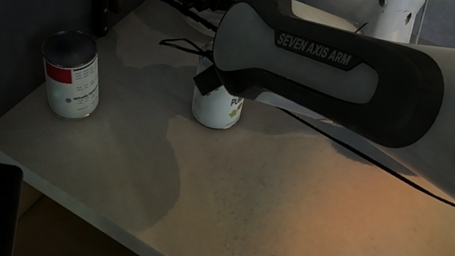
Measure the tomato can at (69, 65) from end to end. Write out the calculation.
Real size ~ 13.0 cm
Endpoints: (69, 30), (71, 120)
Size in the image = sqrt((71 - 69)**2 + (120 - 30)**2) = 90 px
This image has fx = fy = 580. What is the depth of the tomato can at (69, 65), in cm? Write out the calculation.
Distance = focal length * real size / size in the image = 580 * 13.0 / 90 = 83.8 cm
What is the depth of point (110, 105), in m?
0.88
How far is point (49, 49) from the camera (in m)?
0.80
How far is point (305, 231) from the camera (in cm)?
75.5
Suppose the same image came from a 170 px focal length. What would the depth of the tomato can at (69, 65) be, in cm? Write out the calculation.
Distance = focal length * real size / size in the image = 170 * 13.0 / 90 = 24.6 cm
